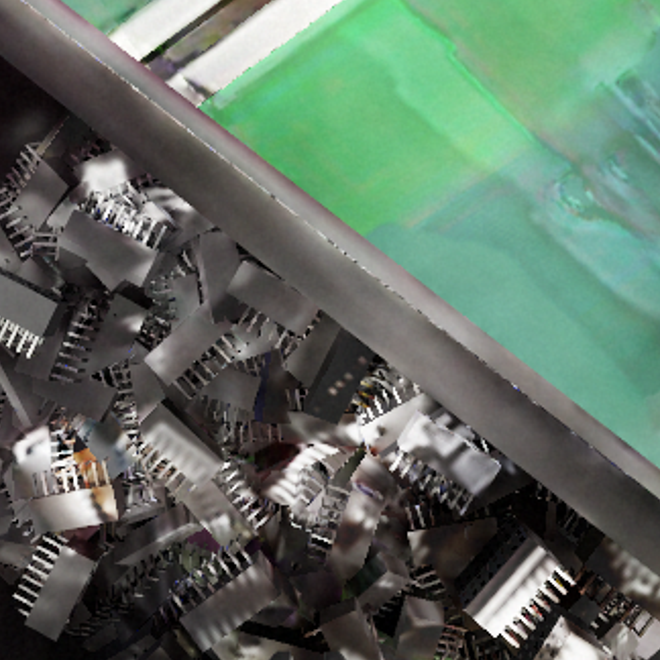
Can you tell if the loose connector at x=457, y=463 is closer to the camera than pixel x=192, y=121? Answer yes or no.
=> no
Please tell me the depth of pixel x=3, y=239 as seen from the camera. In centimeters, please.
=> 12.0 cm
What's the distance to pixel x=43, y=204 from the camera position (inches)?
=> 4.7 in
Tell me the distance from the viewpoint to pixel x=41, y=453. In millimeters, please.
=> 129 mm
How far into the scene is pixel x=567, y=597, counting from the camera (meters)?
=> 0.127 m
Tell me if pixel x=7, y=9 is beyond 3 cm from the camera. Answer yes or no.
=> yes
